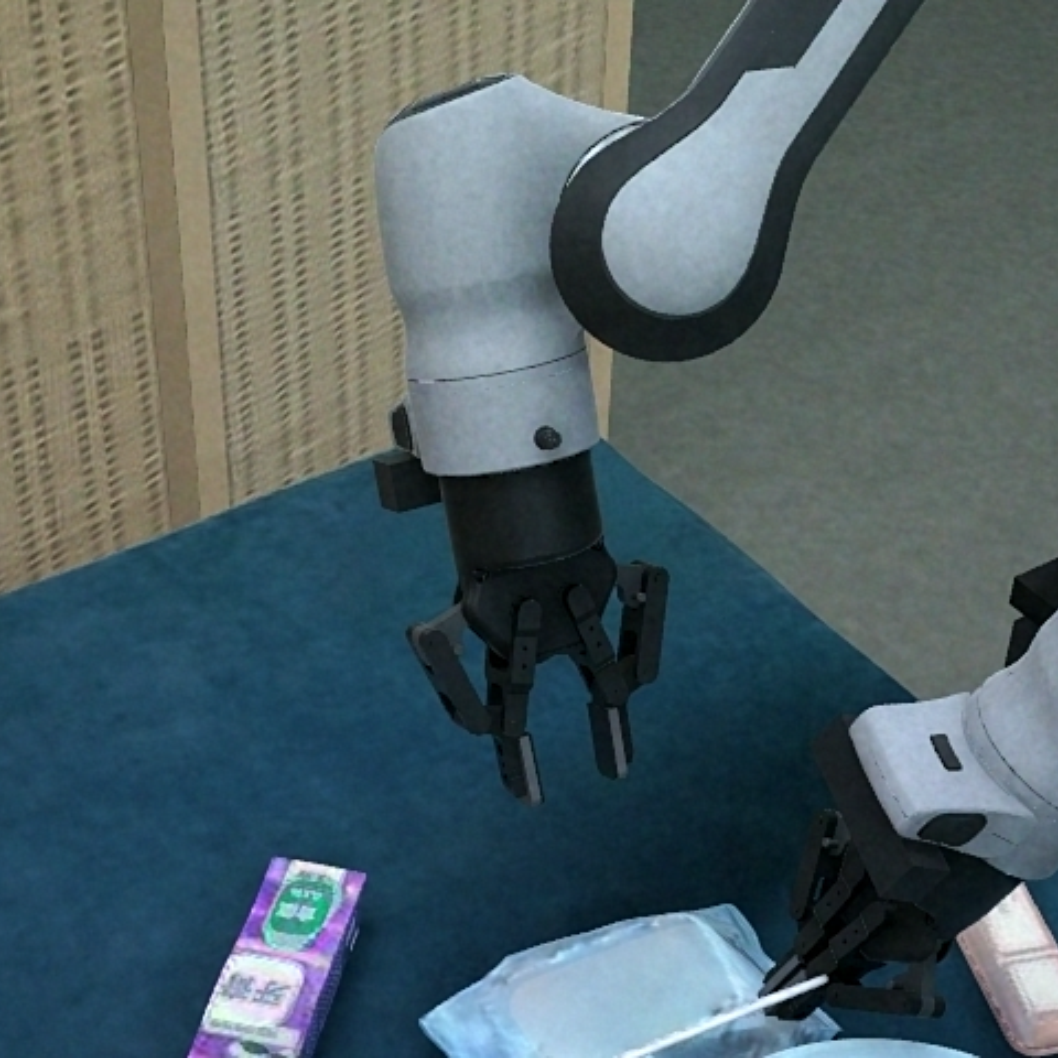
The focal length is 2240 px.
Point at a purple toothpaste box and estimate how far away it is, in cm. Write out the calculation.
Pixel: (250, 1001)
Edge pixels: (233, 949), (336, 988)
Apparent size = √((336 − 233)² + (988 − 949)²) = 110 px
Physical size ≈ 6.0 cm
Depth = focal length × physical size ÷ apparent size = 2240 × 6.0 ÷ 110 = 122.2 cm
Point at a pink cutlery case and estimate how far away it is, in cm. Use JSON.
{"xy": [1032, 1012], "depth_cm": 120.1}
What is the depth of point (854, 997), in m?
1.120
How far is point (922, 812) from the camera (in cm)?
101.4
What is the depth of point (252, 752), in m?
1.366
